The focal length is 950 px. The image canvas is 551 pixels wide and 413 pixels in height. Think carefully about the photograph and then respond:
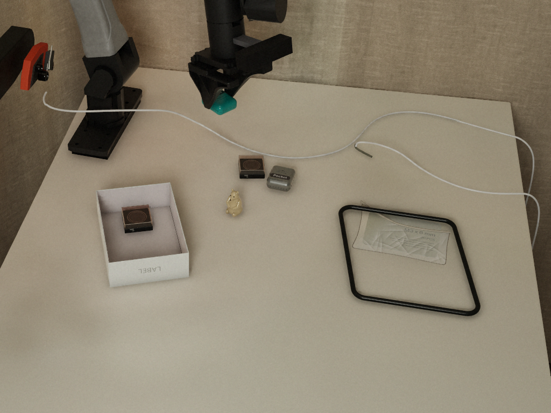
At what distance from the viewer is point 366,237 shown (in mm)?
1464

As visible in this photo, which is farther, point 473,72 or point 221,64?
point 473,72

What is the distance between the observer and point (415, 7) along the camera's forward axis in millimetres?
1691

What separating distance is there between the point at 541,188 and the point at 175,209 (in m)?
0.848

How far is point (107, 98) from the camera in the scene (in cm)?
158.1

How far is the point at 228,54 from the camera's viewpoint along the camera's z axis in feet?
4.739

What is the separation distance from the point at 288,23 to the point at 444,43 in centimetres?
28.6

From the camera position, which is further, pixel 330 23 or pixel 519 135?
pixel 519 135

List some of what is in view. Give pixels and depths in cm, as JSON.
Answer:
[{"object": "grey case", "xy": [287, 177], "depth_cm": 153.6}, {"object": "black case", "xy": [143, 219], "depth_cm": 143.7}, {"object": "beige bear figurine", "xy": [235, 199], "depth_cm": 147.0}, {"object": "white bin", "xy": [123, 253], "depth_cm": 140.3}]

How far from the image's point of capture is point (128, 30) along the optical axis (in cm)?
177.3

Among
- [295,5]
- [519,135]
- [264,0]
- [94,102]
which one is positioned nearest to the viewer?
[264,0]

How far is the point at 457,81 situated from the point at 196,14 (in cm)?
50.3

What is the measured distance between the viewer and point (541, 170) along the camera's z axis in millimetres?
1893

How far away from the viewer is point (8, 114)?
166.2 centimetres

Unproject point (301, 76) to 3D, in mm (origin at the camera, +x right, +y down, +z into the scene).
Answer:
(50, -248, 1805)

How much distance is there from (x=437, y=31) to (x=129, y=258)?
71.9 centimetres

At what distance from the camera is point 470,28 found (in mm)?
1714

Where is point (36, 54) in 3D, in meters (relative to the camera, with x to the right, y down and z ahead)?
(-0.303, -0.193, 1.205)
